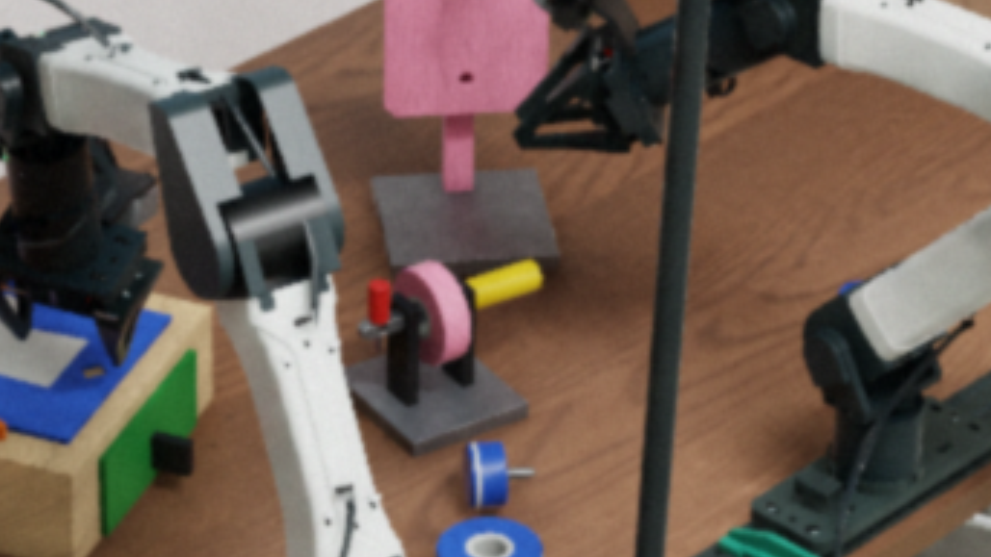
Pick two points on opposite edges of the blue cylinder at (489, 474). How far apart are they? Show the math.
True size ~ 5.2 cm
Endpoints: (462, 477), (534, 470)
Size in the image = sqrt((534 - 462)**2 + (477 - 470)**2) = 72 px
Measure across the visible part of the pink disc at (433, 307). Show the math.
True size ~ 7.0 cm
Endpoints: (417, 266), (453, 357)
Size in the image = sqrt((453 - 417)**2 + (357 - 266)**2) = 98 px
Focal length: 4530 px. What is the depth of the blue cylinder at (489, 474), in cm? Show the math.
Depth = focal length * true size / size in the image = 4530 * 5.2 / 72 = 327.2 cm
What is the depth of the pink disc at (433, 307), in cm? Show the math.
Depth = focal length * true size / size in the image = 4530 * 7.0 / 98 = 323.6 cm
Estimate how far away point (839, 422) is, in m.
3.17
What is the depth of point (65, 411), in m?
3.12
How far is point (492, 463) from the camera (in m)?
3.17
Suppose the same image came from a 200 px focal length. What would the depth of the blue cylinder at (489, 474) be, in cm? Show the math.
Depth = focal length * true size / size in the image = 200 * 5.2 / 72 = 14.4 cm
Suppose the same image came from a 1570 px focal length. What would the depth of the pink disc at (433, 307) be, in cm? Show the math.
Depth = focal length * true size / size in the image = 1570 * 7.0 / 98 = 112.1 cm
